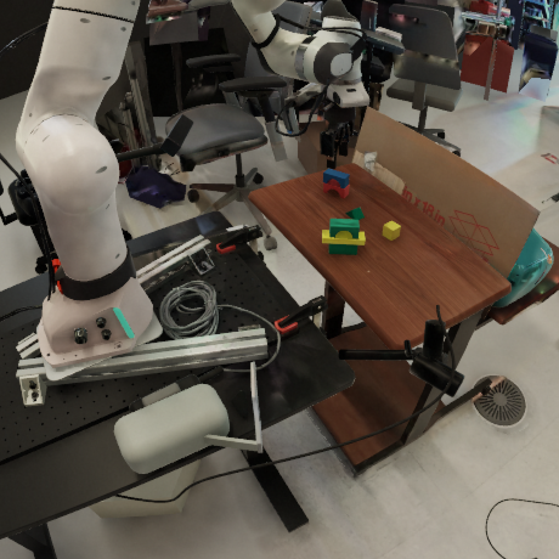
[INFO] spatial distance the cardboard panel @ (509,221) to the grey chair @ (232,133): 50.3 in.
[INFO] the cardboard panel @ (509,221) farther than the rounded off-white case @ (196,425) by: 11.0 in.
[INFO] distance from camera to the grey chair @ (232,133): 72.3 in.
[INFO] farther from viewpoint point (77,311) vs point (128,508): Point (128,508).
